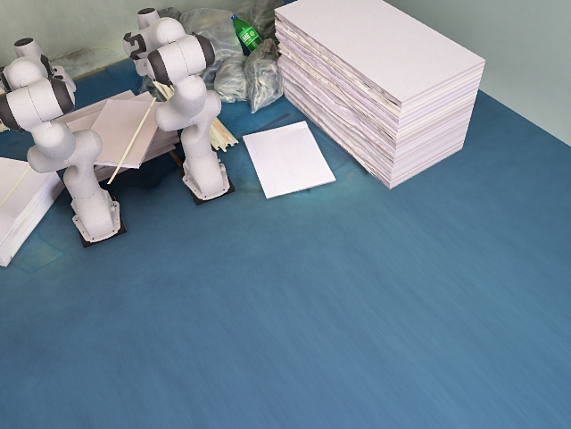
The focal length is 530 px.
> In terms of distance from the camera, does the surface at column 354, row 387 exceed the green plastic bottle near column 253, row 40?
no
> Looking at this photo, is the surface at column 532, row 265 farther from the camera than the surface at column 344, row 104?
no
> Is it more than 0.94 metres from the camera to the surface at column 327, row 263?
yes
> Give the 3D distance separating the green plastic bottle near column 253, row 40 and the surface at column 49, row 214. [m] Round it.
1.3
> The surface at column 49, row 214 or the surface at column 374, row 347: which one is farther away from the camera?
surface at column 49, row 214
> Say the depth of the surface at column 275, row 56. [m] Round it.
2.5
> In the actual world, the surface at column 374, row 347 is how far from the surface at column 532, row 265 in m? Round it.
0.7
